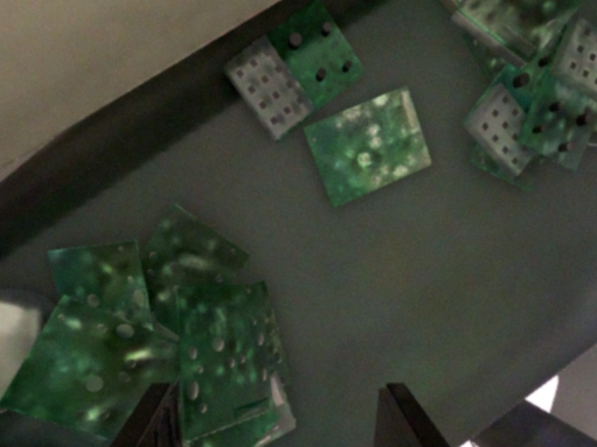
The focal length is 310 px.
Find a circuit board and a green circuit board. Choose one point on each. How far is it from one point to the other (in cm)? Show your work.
Circuit board: at (362, 149), depth ~ 20.9 cm
Green circuit board: at (206, 334), depth ~ 17.2 cm
Gap in the image plane ~ 15.3 cm
Depth gap = 20.9 - 17.2 = 3.7 cm
Straight-line distance = sqrt(gap in the image plane**2 + depth gap**2) = sqrt(15.3**2 + 3.7**2) = 15.7 cm
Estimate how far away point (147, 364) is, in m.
0.166
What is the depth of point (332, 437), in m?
0.240
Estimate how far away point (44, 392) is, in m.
0.149
